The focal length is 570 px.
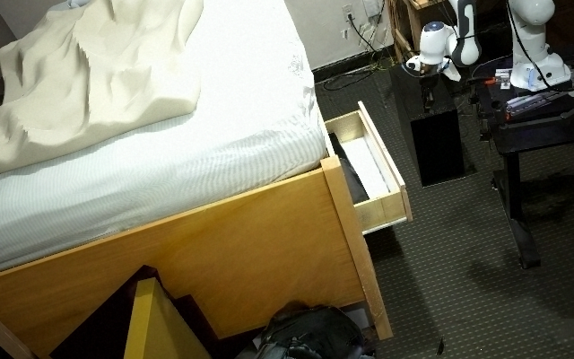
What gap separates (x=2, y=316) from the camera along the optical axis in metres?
2.118

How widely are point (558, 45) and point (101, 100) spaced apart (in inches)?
109.48

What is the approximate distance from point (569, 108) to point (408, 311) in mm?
1093

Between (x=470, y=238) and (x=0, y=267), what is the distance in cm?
205.2

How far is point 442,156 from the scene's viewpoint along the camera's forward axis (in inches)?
117.49

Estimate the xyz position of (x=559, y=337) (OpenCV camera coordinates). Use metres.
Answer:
(1.089, 0.633, 2.290)

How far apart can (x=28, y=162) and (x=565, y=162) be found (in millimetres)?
2530

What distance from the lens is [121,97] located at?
2.178 meters

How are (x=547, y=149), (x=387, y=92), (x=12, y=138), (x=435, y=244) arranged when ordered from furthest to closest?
(x=387, y=92) > (x=547, y=149) > (x=435, y=244) > (x=12, y=138)

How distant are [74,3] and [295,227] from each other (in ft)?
6.229

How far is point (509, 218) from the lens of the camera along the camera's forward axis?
8.843ft

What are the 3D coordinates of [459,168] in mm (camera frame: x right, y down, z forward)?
(916, -59, 3037)

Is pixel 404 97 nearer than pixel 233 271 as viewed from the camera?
No

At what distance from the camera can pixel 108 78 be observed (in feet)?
7.420

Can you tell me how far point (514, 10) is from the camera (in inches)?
80.03

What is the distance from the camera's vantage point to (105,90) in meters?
2.207

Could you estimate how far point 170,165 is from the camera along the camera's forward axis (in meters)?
1.913

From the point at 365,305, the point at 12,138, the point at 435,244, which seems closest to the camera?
the point at 12,138

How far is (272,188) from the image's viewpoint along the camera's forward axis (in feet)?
6.294

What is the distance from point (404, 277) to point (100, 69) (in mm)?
1650

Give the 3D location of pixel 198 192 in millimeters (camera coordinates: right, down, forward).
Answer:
(-305, 45, 1973)

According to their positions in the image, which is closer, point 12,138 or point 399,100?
point 12,138

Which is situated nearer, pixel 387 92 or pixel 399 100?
pixel 399 100
